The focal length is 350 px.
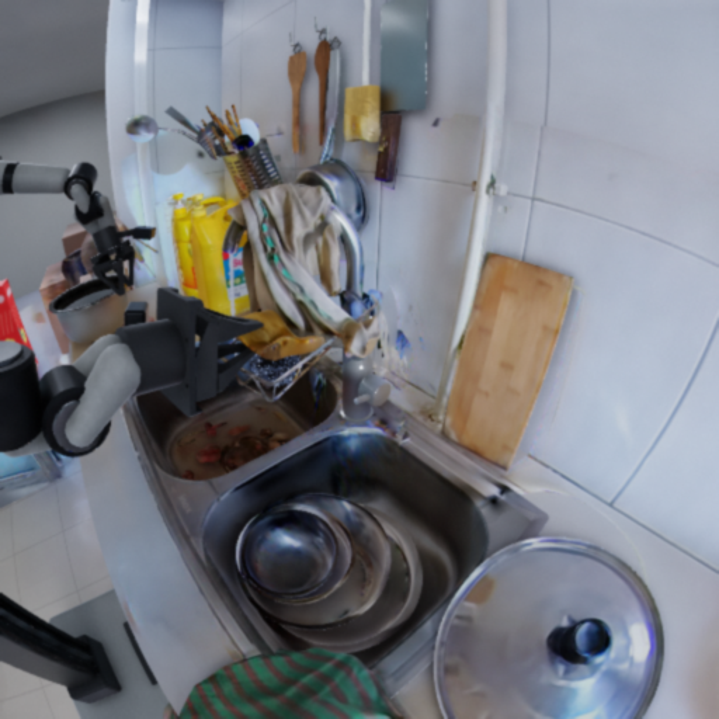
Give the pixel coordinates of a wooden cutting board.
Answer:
(525, 327)

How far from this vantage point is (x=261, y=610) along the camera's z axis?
35.4cm

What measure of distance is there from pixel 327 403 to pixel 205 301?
16.89 inches

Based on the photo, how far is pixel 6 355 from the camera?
14.4 centimetres

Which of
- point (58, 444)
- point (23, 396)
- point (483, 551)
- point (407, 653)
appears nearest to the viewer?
point (23, 396)

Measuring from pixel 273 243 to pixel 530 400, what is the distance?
375 millimetres

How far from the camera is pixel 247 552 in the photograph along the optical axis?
1.404 ft

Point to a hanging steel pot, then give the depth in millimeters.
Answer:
(336, 170), 518 millimeters

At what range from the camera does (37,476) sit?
107.1 centimetres

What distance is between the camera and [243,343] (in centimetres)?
34.0

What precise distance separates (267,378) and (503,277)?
309mm

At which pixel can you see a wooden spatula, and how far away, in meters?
(298, 75), 0.520 meters

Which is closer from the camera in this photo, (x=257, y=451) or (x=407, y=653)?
(x=407, y=653)

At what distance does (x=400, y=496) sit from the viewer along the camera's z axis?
556 millimetres

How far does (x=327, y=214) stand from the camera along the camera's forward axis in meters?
0.400

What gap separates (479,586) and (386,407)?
325 millimetres

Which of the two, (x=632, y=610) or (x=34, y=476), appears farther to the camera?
(x=34, y=476)

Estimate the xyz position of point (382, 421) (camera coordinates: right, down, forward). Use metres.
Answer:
(0.037, 0.100, 0.559)

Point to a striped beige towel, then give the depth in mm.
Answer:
[274, 231], 399 mm

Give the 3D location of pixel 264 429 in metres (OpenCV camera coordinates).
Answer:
(-0.217, 0.159, 0.778)

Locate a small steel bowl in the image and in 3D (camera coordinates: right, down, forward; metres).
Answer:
(285, 558), at (-0.113, 0.306, 0.475)

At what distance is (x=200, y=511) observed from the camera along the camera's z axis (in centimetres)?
40.0
